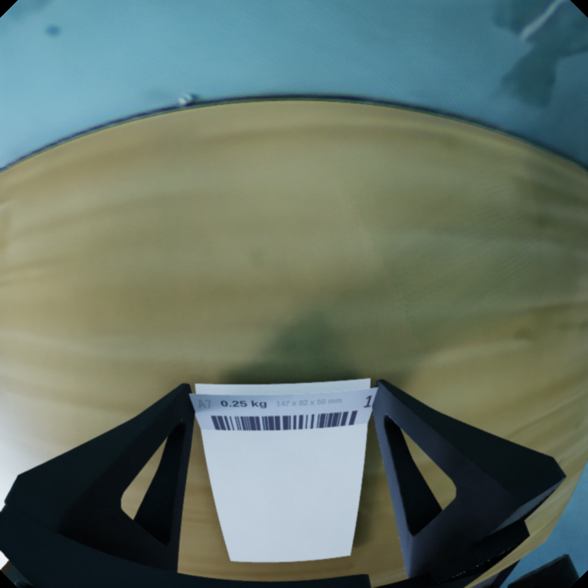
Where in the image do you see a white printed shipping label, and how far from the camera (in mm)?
[357, 408], 109 mm

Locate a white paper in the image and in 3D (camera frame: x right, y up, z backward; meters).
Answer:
(289, 473), at (-0.002, -0.086, -0.114)

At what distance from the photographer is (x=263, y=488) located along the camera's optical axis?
0.372 feet

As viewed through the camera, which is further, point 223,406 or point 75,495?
point 223,406

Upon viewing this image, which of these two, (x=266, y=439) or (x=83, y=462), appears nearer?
(x=83, y=462)

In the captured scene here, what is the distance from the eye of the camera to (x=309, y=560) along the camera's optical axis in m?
0.117

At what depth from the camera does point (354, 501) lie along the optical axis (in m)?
0.117

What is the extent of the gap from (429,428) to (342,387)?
0.053 metres

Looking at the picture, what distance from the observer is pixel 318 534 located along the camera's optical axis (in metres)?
0.117

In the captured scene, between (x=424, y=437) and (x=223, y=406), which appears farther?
(x=223, y=406)

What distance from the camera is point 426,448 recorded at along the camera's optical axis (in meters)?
0.064

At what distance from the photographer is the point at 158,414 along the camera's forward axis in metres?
0.071

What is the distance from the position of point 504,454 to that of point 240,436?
4.05 inches

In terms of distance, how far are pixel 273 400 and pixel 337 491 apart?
68mm

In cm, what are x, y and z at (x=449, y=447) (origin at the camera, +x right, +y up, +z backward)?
(3.8, -3.8, -5.4)

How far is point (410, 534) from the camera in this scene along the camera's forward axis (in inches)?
2.45

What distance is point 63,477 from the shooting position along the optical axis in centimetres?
3.4

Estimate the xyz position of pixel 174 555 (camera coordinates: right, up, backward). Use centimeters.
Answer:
(-4.1, -8.9, -5.9)

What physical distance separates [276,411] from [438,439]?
0.066 m
